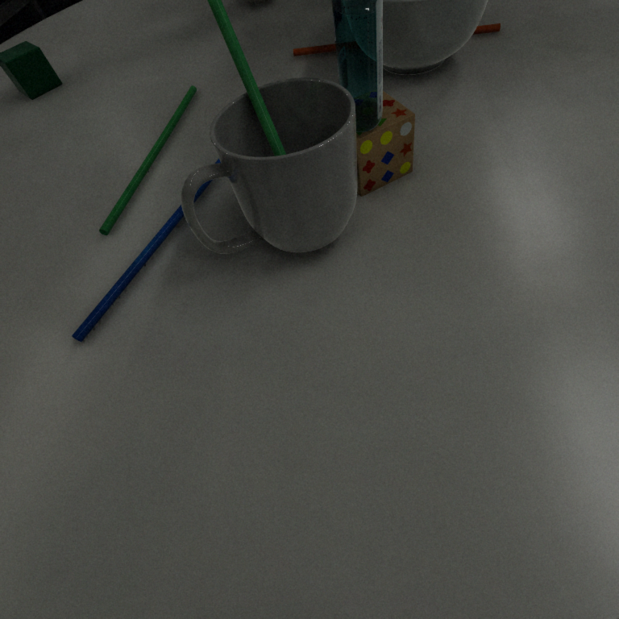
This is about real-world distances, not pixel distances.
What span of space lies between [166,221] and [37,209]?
15.3 cm

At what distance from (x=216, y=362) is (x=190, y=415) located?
3.8 centimetres

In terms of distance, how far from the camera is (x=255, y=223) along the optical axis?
10.95 inches

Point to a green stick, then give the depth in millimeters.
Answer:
(227, 35), 253 millimeters

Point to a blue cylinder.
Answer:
[89, 325]

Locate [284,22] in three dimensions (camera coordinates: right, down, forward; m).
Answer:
(-0.037, -0.424, 0.577)

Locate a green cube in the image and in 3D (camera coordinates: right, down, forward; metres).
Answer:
[31, 64], at (-0.378, -0.333, 0.532)

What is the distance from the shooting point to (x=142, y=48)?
1.972 ft

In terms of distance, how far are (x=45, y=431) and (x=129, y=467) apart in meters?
0.070

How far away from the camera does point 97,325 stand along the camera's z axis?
299 mm

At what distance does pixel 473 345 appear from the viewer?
0.800ft

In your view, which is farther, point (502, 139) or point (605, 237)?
point (502, 139)

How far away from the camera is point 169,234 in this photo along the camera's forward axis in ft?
1.137

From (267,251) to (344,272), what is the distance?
68 millimetres

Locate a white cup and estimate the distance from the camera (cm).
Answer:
(317, 202), 25.0 cm

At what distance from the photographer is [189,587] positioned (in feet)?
0.636

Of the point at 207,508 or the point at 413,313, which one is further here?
the point at 413,313

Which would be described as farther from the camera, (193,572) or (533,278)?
(533,278)

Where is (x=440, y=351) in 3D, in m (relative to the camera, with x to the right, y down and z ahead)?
(0.082, 0.026, 0.245)

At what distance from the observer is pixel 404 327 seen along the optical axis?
25.8cm

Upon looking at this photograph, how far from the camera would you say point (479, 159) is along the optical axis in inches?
13.44
